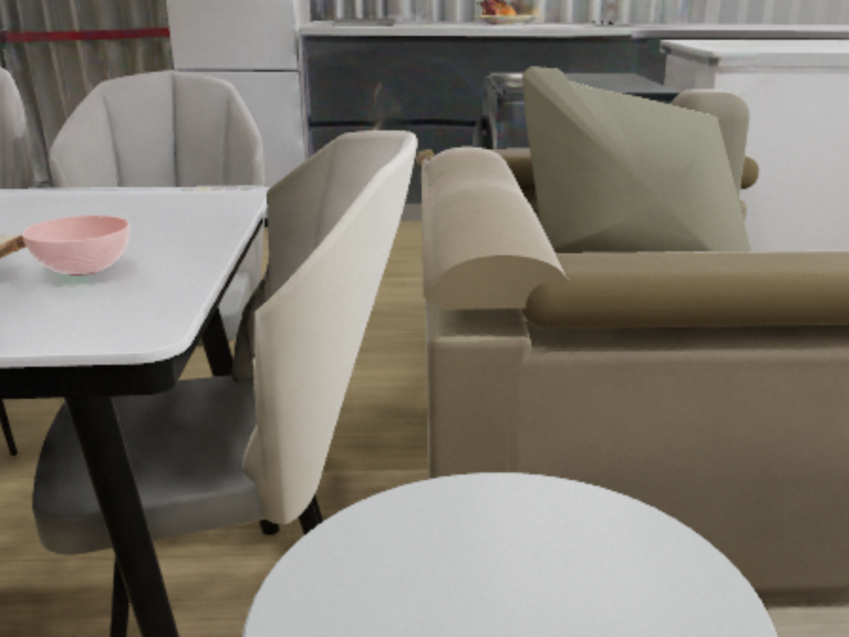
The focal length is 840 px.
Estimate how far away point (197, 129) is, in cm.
202.2
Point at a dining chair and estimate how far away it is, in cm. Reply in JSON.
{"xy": [273, 430], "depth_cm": 108.2}
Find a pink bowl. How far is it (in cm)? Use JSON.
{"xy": [87, 235], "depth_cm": 116.7}
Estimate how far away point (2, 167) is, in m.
2.199
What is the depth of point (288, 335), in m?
1.030
